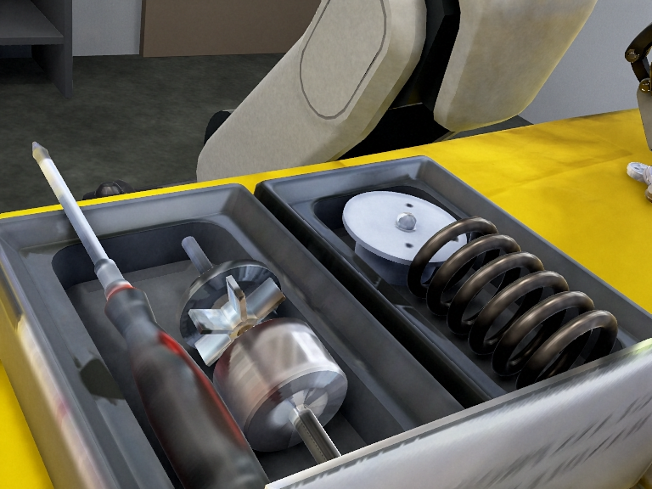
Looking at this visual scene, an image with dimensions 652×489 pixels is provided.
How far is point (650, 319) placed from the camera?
315 millimetres

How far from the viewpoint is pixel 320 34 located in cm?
70.7

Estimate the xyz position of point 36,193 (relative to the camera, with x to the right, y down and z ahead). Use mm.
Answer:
(-740, -129, 1720)

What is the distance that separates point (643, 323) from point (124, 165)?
5.859 ft

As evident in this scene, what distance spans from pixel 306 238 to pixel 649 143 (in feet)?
1.011

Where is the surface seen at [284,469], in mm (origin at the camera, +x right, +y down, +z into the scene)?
(-15, 81, 242)

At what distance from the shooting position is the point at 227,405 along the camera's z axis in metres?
0.238

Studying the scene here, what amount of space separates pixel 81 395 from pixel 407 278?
163 mm

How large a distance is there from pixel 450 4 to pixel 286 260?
16.17 inches

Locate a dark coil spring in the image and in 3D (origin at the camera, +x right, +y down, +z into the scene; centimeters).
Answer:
(483, 232), at (7.5, -0.6, 32.3)

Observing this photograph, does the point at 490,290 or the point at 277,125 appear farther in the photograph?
the point at 277,125

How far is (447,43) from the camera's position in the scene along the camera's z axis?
64.7cm

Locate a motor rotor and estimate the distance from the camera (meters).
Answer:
(295, 396), 0.230 meters

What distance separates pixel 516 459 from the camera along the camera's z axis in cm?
17.3

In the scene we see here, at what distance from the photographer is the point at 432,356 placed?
263 millimetres

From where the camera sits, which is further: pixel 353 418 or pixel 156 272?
pixel 156 272

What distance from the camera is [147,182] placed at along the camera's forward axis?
187.2 centimetres

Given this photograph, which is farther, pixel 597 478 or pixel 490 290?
pixel 490 290

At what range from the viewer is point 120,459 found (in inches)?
7.99
